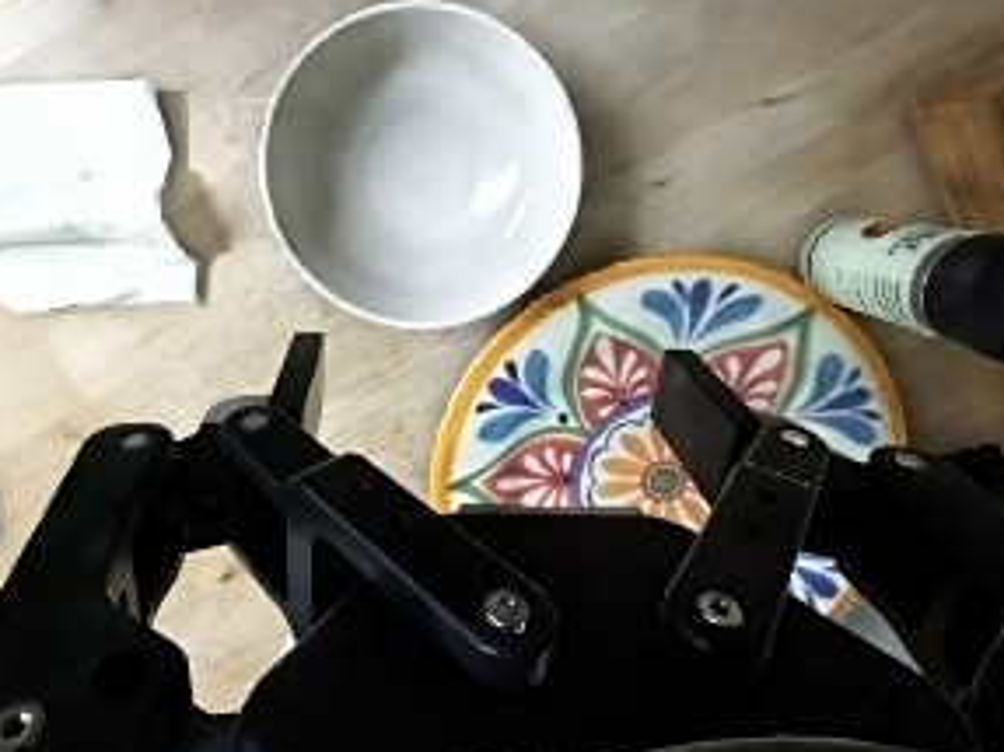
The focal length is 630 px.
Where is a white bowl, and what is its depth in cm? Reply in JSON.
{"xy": [456, 113], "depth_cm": 31.9}
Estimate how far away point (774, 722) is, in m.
0.069
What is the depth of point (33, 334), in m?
0.347
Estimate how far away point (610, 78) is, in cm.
32.6
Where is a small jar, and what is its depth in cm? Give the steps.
Pixel: (872, 267)
Endpoints: (866, 314), (899, 220)
Apparent size = sqrt((899 - 866)^2 + (314 - 220)^2) = 100 px
Physical size ≈ 4.6 cm
Depth = focal length * physical size / apparent size = 630 * 4.6 / 100 = 29.0 cm
